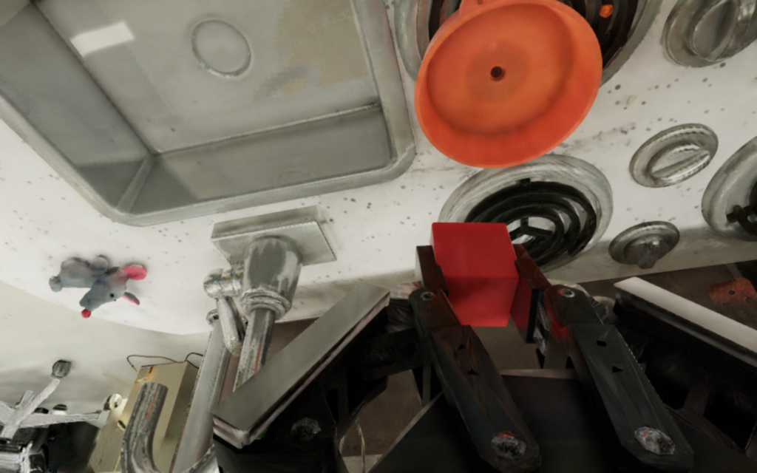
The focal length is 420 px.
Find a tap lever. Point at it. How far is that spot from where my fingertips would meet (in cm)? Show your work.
Where the fingertips would meet: at (466, 265), depth ≈ 17.3 cm
Tap lever: at (233, 321), depth ≈ 33.9 cm
Forward = object depth - fingertip depth = 33.9 - 17.3 = 16.6 cm
Right of the fingertips ≈ -15.1 cm
Down from the fingertips ≈ 5.6 cm
Straight-line distance = sqrt(forward^2 + right^2 + down^2) = sqrt(16.6^2 + (-15.1)^2 + 5.6^2) = 23.1 cm
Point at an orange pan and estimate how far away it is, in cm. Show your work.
Location: (494, 56)
Edges: (415, 84), (600, 84)
Span in pixels = 600 - 415 = 185 px
Real span ≈ 8.9 cm
Depth = focal length * real span / span in pixels = 420 * 8.9 / 185 = 20.2 cm
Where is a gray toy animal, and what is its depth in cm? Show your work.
Location: (99, 284)
Edges: (96, 257), (100, 305)
Span in pixels = sqrt((100 - 96)^2 + (305 - 257)^2) = 48 px
Real span ≈ 4.3 cm
Depth = focal length * real span / span in pixels = 420 * 4.3 / 48 = 37.6 cm
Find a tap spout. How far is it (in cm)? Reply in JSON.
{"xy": [140, 460], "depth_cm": 26.2}
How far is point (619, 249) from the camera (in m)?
0.364
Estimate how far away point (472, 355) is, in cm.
9.5
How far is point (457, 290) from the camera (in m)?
0.152
